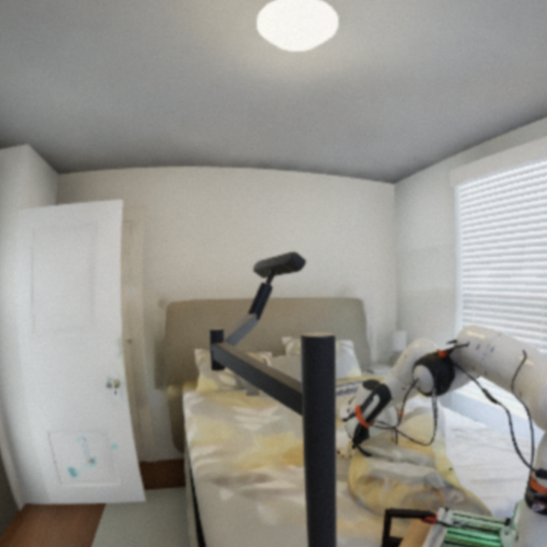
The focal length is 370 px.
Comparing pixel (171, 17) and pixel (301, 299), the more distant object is pixel (301, 299).
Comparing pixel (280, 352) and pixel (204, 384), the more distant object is pixel (280, 352).
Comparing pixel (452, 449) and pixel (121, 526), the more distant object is pixel (121, 526).
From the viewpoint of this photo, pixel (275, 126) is 2.32 metres away.
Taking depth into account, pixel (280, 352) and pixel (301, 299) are 0.46 metres apart.
